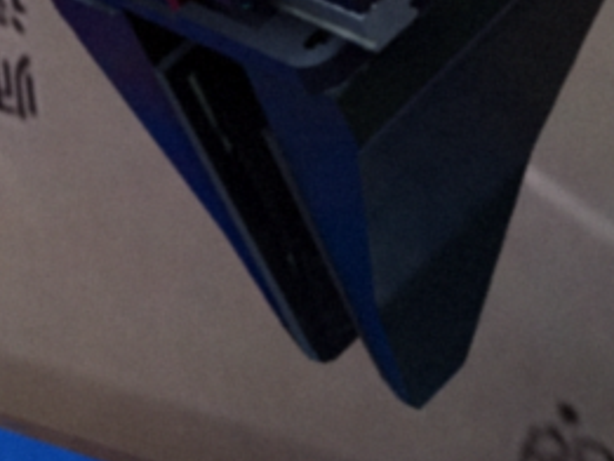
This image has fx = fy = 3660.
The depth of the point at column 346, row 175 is 532 mm.
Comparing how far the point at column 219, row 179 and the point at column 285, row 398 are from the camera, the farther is the point at column 285, row 398.
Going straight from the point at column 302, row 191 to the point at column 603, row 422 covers 308 mm.
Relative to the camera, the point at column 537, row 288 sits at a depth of 837 mm.
